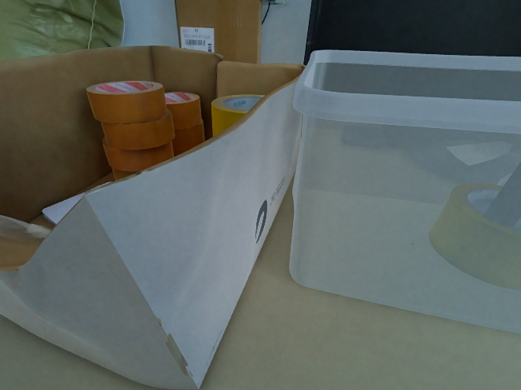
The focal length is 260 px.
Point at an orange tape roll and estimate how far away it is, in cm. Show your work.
Pixel: (130, 105)
Endpoints: (90, 105), (165, 98)
Size in pixels = √((165 - 90)² + (105 - 98)²) = 75 px
True size ≈ 9.8 cm
Distance = focal length · true size / size in pixels = 260 · 9.8 / 75 = 34.0 cm
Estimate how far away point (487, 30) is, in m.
0.448
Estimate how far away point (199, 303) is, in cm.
20.0
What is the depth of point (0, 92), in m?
0.294
